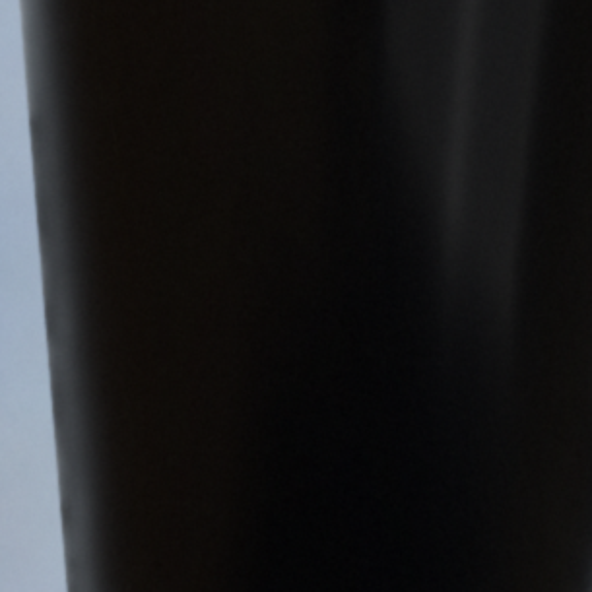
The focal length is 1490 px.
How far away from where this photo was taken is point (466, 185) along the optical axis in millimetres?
64

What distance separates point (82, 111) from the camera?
68 mm

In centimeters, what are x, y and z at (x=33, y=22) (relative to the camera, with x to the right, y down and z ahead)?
(-1.2, -1.3, 7.0)

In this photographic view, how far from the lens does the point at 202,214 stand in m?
0.065

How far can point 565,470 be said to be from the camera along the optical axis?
73 mm

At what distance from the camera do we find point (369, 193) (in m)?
0.063

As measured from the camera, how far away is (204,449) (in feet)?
0.230

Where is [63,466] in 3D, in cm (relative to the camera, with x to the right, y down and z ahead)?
(-1.3, 0.9, 8.0)

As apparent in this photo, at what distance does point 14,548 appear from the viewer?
0.217m

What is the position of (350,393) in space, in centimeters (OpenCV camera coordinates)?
(0.2, 0.4, 6.7)

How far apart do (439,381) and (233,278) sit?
10 millimetres

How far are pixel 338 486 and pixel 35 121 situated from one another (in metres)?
0.023

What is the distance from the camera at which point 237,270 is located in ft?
0.215

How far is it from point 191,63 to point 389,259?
0.012 metres

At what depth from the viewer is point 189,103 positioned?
0.063 metres
